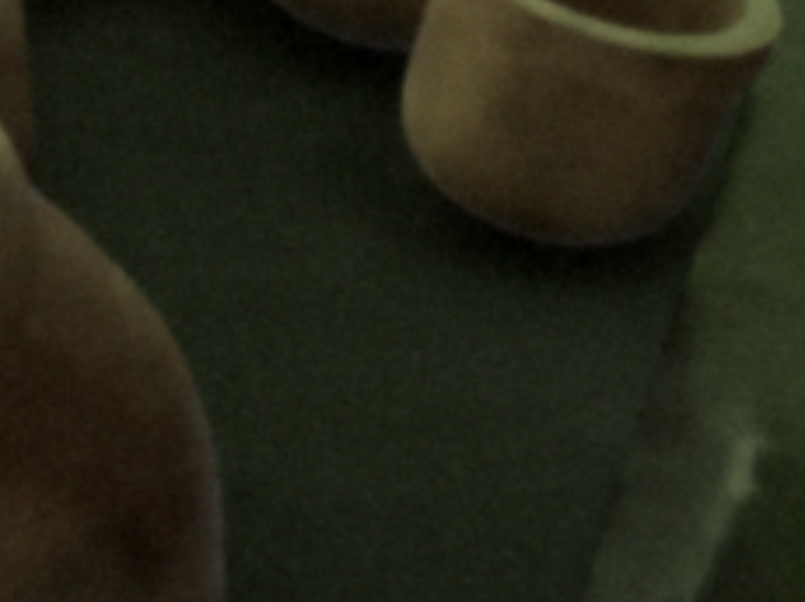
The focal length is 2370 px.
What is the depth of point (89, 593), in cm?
14.4
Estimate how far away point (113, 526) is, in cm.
14.3
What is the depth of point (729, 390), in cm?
22.3
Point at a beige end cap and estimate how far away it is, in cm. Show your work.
Pixel: (523, 43)
Edge pixels: (423, 21), (724, 121)
Apparent span = √((724 − 423)² + (121 − 21)²) = 317 px
Actual span ≈ 3.2 cm
Depth = focal length × actual span ÷ apparent span = 2370 × 3.2 ÷ 317 = 23.9 cm
